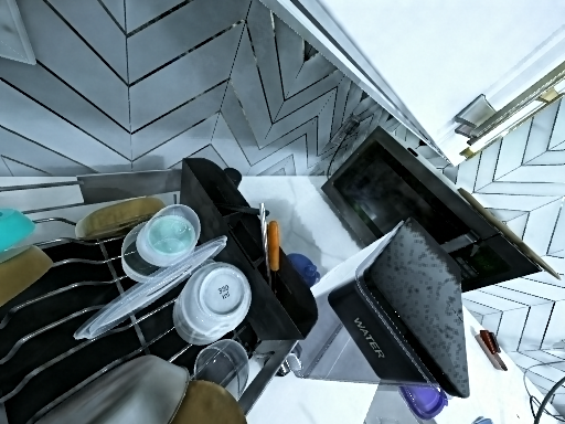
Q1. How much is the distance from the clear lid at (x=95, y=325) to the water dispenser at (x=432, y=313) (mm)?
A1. 312 millimetres

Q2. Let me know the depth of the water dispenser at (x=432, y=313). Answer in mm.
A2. 194 millimetres

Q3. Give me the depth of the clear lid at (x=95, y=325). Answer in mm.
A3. 135 millimetres

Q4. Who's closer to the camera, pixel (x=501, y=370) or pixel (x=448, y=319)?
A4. pixel (x=448, y=319)

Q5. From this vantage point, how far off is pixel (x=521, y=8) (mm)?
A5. 74 millimetres

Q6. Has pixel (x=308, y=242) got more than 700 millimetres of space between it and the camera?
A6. no

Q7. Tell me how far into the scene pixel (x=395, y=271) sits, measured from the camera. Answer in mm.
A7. 206 millimetres

